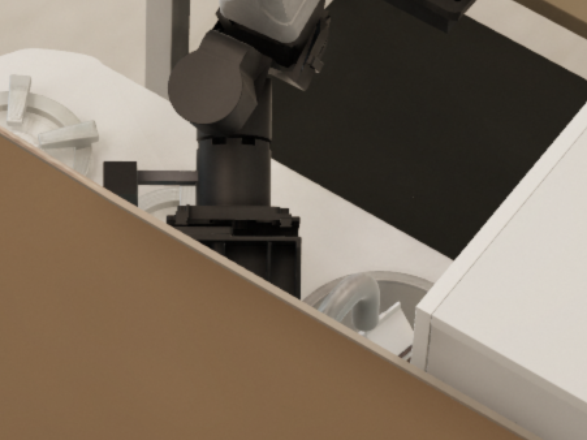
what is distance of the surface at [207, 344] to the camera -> Roughly 9.2 feet from the viewpoint.
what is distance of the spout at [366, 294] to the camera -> Roughly 9.6 feet from the viewpoint.
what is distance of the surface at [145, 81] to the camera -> Roughly 12.2 feet from the viewpoint.
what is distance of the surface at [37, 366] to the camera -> Roughly 9.8 feet from the viewpoint.
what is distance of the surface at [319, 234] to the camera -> Roughly 10.3 feet from the viewpoint.
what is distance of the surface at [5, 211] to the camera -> Roughly 9.4 feet from the viewpoint.
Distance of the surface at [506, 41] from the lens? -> 12.8 feet or so.
